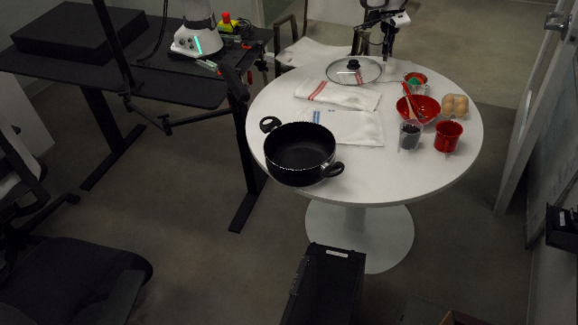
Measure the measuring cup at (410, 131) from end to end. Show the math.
Physical size ≈ 11.6 cm
Endpoints: (409, 150), (412, 118)
Size in pixels = sqrt((412 - 409)^2 + (150 - 118)^2) = 32 px
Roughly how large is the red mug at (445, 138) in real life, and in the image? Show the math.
Physical size ≈ 11.4 cm
Endpoints: (440, 151), (452, 121)
Size in pixels = sqrt((452 - 440)^2 + (151 - 121)^2) = 32 px
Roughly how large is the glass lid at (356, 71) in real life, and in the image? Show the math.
Physical size ≈ 24.1 cm
Endpoints: (326, 71), (382, 71)
Size in pixels = 382 - 326 = 56 px
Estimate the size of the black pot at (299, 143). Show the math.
Physical size ≈ 24.9 cm
Endpoints: (264, 155), (335, 143)
Size in pixels = sqrt((335 - 264)^2 + (155 - 143)^2) = 72 px
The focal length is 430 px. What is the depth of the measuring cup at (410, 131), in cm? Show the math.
Depth = focal length * physical size / size in pixels = 430 * 11.6 / 32 = 155.9 cm
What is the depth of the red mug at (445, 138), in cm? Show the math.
Depth = focal length * physical size / size in pixels = 430 * 11.4 / 32 = 153.2 cm
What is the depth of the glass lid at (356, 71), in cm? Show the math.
Depth = focal length * physical size / size in pixels = 430 * 24.1 / 56 = 185.1 cm
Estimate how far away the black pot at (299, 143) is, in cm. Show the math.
Depth = focal length * physical size / size in pixels = 430 * 24.9 / 72 = 148.7 cm
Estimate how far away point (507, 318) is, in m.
1.759
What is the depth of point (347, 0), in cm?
267.9
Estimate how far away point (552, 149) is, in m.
2.021
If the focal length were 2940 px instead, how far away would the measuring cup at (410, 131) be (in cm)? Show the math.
Depth = focal length * physical size / size in pixels = 2940 * 11.6 / 32 = 1065.8 cm
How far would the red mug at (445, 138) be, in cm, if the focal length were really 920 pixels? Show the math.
Depth = focal length * physical size / size in pixels = 920 * 11.4 / 32 = 327.8 cm
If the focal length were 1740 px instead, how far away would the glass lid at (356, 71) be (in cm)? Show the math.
Depth = focal length * physical size / size in pixels = 1740 * 24.1 / 56 = 748.8 cm
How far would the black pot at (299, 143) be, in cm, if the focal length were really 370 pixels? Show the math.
Depth = focal length * physical size / size in pixels = 370 * 24.9 / 72 = 128.0 cm
